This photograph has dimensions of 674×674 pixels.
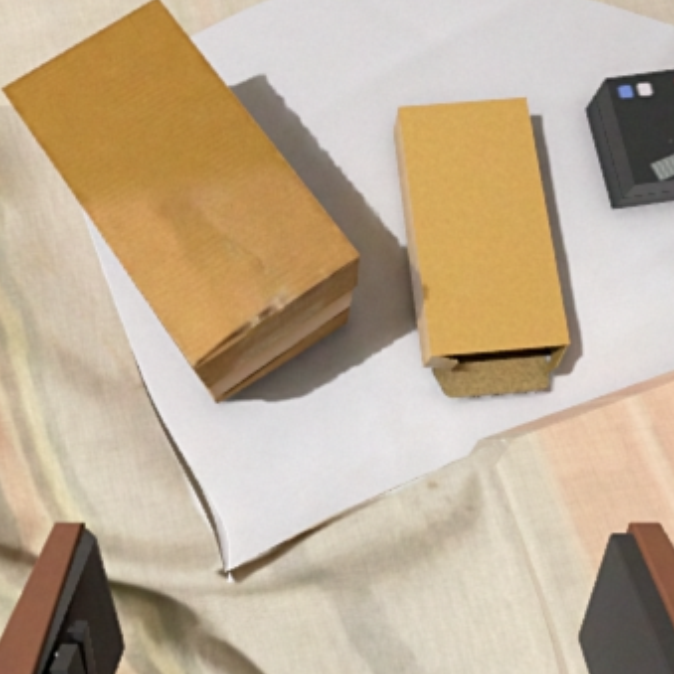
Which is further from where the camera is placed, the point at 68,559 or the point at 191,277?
the point at 191,277

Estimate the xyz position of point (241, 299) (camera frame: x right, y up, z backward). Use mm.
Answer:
(-55, 22, -435)

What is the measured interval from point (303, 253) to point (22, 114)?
19.2 cm

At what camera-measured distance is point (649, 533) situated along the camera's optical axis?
0.359 ft

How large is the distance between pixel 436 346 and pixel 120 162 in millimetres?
247

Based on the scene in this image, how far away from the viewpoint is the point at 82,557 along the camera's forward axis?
0.104 metres

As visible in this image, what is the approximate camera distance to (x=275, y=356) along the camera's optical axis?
53.0 cm

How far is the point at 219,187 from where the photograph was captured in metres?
0.452

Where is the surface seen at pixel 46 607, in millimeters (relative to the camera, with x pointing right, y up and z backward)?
(-37, -34, -97)

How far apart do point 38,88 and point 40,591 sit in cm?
43.5

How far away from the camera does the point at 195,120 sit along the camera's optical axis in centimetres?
46.3

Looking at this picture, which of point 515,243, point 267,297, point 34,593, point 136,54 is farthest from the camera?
point 515,243

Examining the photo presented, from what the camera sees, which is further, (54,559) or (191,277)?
(191,277)

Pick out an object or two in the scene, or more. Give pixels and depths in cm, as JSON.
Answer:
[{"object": "yellow-brown cardboard box", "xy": [504, 263], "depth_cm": 56.6}]

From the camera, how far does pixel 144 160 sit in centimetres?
45.5

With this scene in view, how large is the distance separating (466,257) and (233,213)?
0.640 feet

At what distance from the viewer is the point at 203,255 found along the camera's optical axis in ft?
1.447

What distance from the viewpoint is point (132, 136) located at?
0.459m
